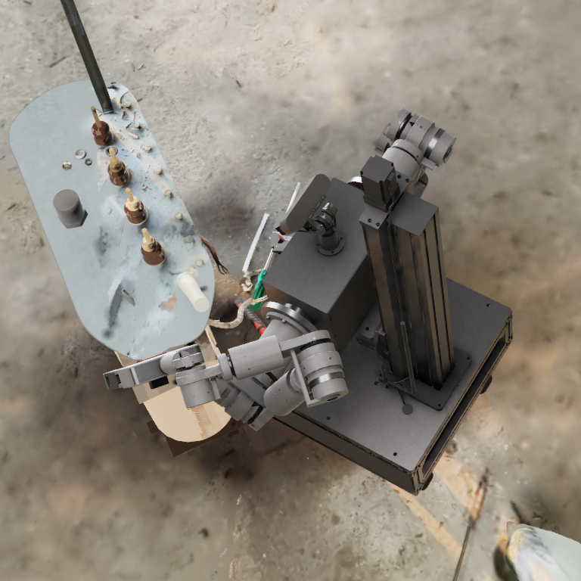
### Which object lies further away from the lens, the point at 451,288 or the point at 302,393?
the point at 451,288

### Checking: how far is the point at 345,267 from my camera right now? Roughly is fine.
3.5 m

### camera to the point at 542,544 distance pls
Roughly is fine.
3.9 m

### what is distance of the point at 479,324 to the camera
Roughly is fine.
3.9 m

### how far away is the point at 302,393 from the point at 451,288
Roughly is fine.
0.9 m

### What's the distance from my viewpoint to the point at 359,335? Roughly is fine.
3.6 m

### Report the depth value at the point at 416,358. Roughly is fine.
3.7 m

